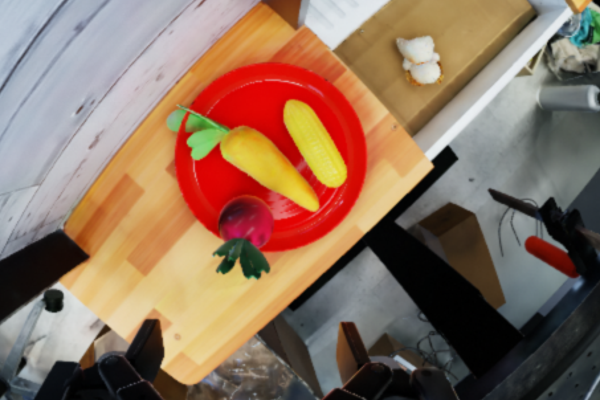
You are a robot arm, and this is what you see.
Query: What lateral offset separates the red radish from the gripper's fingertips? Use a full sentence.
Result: I need to move sideways to line up with the red radish, and the move is 0.012 metres to the left.
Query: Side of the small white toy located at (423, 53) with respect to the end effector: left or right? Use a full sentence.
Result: To center on the small white toy located at (423, 53), the arm must translate right.
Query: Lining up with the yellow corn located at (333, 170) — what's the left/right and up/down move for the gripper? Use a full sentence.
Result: The lateral and vertical move bringing the gripper in line with the yellow corn is 0.068 metres to the right and 0.060 metres up.
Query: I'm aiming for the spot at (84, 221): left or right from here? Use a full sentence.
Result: Relative to my fingers, the spot at (84, 221) is on my left.
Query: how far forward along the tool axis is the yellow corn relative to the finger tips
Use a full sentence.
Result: The yellow corn lies ahead of the gripper tips, along the gripper axis, by 0.168 metres.
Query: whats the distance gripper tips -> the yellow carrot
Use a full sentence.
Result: From the fingertips, the distance to the yellow carrot comes to 0.176 metres.
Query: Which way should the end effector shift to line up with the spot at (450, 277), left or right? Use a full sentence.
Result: Compared with the jaws, the spot at (450, 277) is off to the right.
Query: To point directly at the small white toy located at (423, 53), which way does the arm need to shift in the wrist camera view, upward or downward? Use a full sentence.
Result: The gripper, to aim squarely at the small white toy located at (423, 53), must move in the image up.
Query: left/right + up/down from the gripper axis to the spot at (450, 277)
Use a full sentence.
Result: To center the spot at (450, 277) on the tool axis, the gripper moves 0.286 metres to the right and 0.108 metres down.
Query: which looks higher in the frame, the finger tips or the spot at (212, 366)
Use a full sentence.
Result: The finger tips are higher in the frame.
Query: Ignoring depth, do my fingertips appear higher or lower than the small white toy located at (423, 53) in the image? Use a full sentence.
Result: The fingertips are lower in the image.
